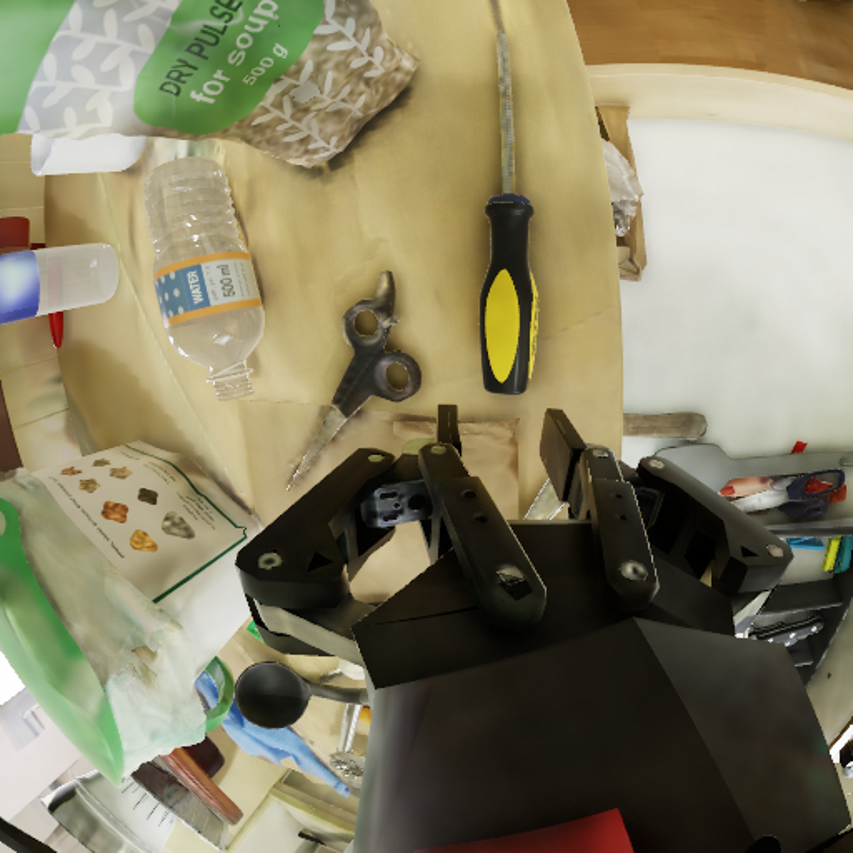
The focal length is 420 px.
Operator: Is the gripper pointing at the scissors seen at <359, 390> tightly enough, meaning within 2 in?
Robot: no
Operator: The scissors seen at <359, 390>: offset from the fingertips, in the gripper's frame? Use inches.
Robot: 2.8 in to the left, 0.5 in down and 3.0 in forward
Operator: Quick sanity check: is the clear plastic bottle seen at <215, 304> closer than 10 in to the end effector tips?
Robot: yes
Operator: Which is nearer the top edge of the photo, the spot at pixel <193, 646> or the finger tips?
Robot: the finger tips
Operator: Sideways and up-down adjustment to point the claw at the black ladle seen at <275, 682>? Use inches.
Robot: 8.1 in to the left and 14.5 in down
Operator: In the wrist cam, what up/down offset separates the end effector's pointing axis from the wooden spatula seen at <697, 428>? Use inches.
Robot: 3.1 in down
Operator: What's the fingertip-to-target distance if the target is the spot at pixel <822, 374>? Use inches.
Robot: 15.2 in
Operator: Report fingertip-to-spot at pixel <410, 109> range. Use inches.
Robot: 7.1 in
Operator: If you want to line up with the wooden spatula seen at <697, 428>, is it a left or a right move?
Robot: right
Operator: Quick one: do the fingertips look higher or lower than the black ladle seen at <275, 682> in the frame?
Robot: higher
